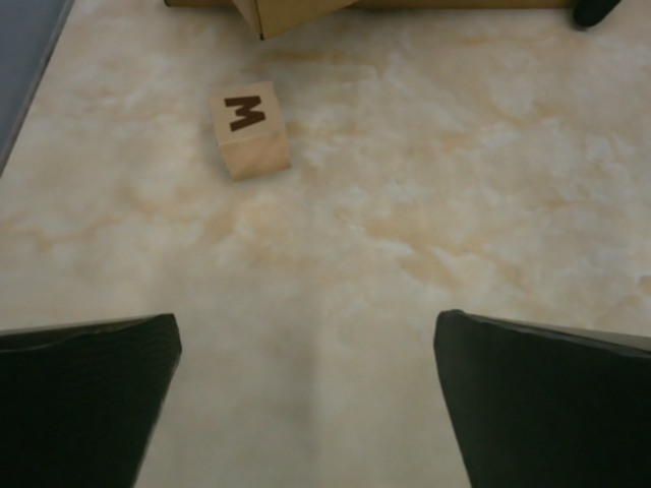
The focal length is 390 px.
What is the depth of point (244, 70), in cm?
22.1
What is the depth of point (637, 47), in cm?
22.5
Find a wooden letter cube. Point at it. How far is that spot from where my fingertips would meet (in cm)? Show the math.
Where the fingertips would meet: at (307, 305), depth: about 8.9 cm
Wooden letter cube: at (246, 133), depth: about 16.6 cm
Ahead = object depth - fingertip depth = 16.6 - 8.9 = 7.7 cm
Right of the fingertips: about -3.0 cm
Down from the fingertips: about -6.2 cm
Total distance = sqrt(ahead^2 + right^2 + down^2) = sqrt(7.7^2 + (-3.0)^2 + (-6.2)^2) = 10.3 cm
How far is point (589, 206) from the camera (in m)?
0.187
